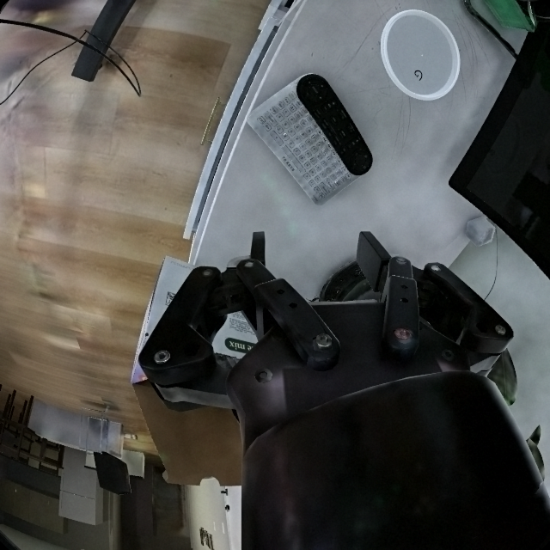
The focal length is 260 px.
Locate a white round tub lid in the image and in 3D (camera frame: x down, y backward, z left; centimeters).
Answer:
[430, 77], at (-24.2, -22.0, -19.1)

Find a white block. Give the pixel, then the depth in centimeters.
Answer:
(481, 229), 35.4 centimeters

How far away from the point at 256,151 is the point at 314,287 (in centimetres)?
24.1

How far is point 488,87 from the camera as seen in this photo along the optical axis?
0.219 meters

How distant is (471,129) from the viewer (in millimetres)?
266

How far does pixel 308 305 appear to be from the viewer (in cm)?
8.7

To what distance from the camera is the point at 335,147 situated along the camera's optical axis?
0.252 m

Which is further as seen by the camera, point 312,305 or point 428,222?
point 428,222

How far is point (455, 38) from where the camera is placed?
0.178m

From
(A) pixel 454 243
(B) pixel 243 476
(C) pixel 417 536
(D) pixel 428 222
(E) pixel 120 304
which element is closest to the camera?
(C) pixel 417 536

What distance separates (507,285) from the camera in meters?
0.375

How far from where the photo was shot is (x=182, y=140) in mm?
771

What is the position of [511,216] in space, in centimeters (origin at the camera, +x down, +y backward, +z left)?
(-6.3, -20.0, -25.7)

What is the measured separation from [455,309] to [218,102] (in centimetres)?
61.3

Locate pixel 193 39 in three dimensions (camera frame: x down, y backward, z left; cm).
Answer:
(-71.3, -54.8, 24.6)

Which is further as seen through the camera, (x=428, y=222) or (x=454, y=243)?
(x=454, y=243)

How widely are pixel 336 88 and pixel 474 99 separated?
0.216 metres

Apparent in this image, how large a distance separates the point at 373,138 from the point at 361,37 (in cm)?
12.7

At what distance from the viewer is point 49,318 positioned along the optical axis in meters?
1.220
